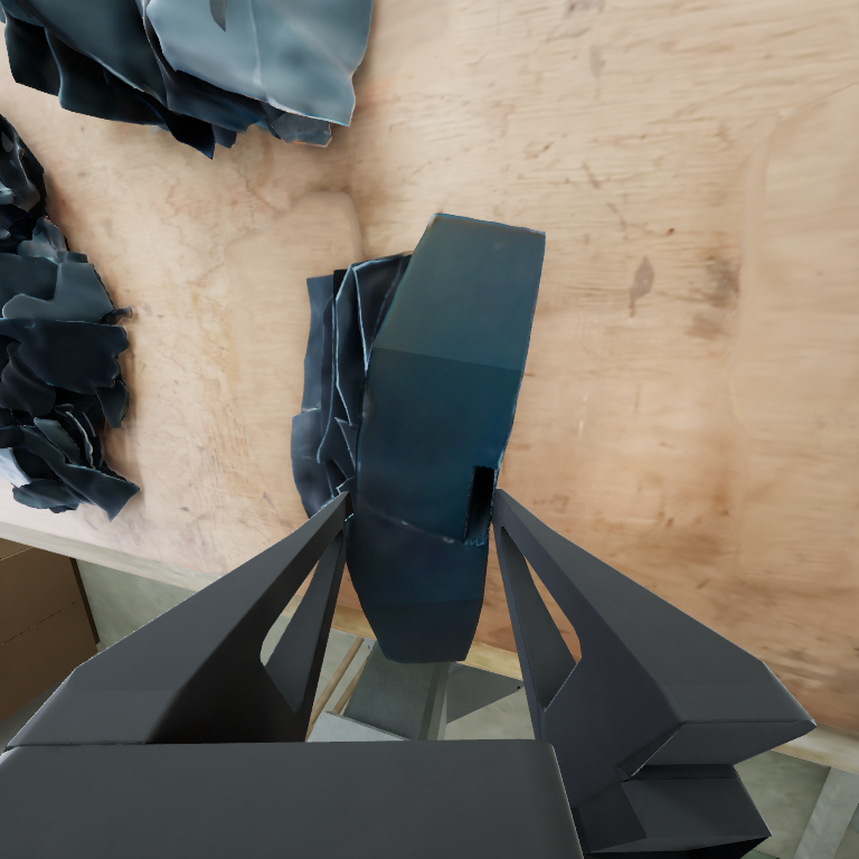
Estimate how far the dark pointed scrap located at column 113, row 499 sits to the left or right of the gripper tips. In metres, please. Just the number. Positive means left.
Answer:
0.305
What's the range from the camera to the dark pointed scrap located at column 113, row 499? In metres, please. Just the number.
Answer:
0.262
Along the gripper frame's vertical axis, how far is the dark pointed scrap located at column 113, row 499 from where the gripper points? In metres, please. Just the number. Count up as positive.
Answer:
-0.107
